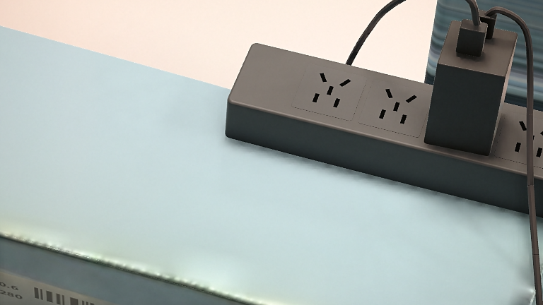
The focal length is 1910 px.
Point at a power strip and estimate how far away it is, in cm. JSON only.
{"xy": [377, 115], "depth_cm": 111.9}
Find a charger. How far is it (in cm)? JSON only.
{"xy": [472, 61], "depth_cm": 106.5}
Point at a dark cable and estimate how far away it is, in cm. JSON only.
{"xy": [532, 224], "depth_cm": 108.4}
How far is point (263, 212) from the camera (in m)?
1.102
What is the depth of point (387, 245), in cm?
109.1
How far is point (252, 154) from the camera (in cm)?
113.3
